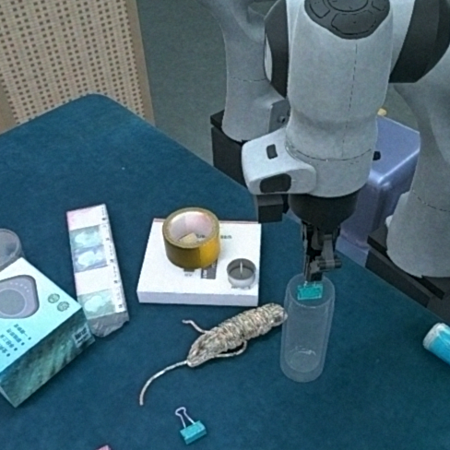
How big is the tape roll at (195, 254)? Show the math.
Real size ≈ 11.4 cm
Edge pixels: (189, 207), (193, 269)
Size in the image = sqrt((193 - 189)^2 + (269 - 207)^2) = 62 px
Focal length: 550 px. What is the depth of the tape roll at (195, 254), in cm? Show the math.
Depth = focal length * real size / size in the image = 550 * 11.4 / 62 = 101.1 cm
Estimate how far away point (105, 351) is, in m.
0.909
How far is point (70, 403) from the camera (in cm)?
85.1
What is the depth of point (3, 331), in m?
0.835
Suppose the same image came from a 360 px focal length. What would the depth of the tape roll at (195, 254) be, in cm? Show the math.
Depth = focal length * real size / size in the image = 360 * 11.4 / 62 = 66.2 cm
